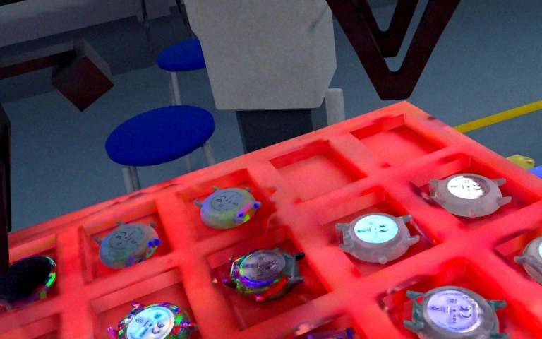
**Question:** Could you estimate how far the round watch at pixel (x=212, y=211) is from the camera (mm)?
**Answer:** 360 millimetres

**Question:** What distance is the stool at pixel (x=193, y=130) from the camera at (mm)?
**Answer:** 1372 millimetres

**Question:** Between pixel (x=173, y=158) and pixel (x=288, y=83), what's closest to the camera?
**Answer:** pixel (x=288, y=83)

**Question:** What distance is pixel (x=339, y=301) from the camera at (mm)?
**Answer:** 271 millimetres

